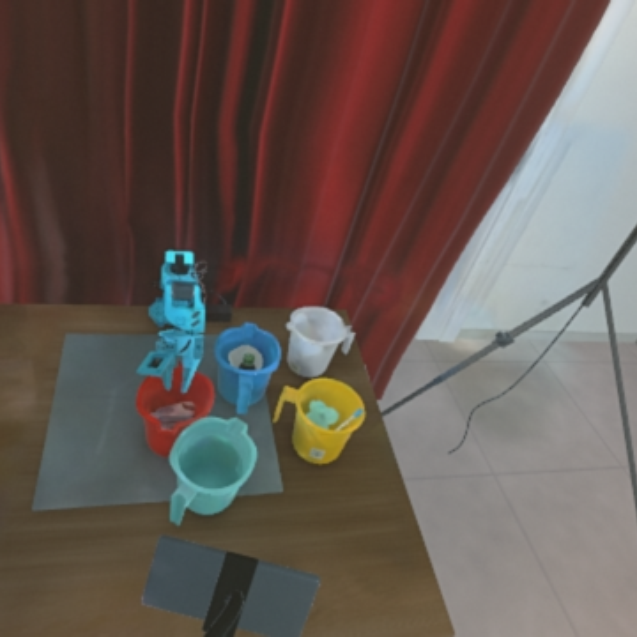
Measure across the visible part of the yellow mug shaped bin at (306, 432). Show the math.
Actual span ≈ 14.0 cm
Opposite edges: (283, 391), (348, 438)
Span in pixels = √((348 − 283)² + (438 − 391)²) = 80 px
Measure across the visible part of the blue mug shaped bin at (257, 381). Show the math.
Actual span ≈ 15.1 cm
Opposite edges: (224, 398), (259, 329)
Span in pixels = √((259 − 224)² + (398 − 329)²) = 77 px
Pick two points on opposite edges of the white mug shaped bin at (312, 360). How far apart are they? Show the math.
Actual span ≈ 15.1 cm
Opposite edges: (288, 364), (337, 315)
Span in pixels = √((337 − 288)² + (364 − 315)²) = 69 px
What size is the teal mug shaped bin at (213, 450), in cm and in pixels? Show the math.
Actual span ≈ 14.8 cm
Opposite edges: (213, 417), (213, 512)
Span in pixels = 512 − 417 = 95 px
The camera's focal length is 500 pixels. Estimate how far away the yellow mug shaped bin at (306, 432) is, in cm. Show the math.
Depth = focal length × actual span ÷ span in pixels = 500 × 14.0 ÷ 80 = 87.5 cm
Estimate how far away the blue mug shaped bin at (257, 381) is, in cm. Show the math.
Depth = focal length × actual span ÷ span in pixels = 500 × 15.1 ÷ 77 = 98.1 cm
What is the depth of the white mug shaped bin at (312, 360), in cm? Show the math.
Depth = focal length × actual span ÷ span in pixels = 500 × 15.1 ÷ 69 = 109.4 cm
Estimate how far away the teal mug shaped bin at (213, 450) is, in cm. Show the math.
Depth = focal length × actual span ÷ span in pixels = 500 × 14.8 ÷ 95 = 77.9 cm
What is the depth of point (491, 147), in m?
1.347
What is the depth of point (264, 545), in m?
0.796
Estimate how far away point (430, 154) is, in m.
1.330
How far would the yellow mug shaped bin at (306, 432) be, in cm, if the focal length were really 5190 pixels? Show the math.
Depth = focal length × actual span ÷ span in pixels = 5190 × 14.0 ÷ 80 = 908.2 cm
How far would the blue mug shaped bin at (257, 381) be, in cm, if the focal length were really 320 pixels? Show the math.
Depth = focal length × actual span ÷ span in pixels = 320 × 15.1 ÷ 77 = 62.8 cm
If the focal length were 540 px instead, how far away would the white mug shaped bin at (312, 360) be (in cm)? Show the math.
Depth = focal length × actual span ÷ span in pixels = 540 × 15.1 ÷ 69 = 118.2 cm
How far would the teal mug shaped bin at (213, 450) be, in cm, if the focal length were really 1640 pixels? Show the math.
Depth = focal length × actual span ÷ span in pixels = 1640 × 14.8 ÷ 95 = 255.5 cm
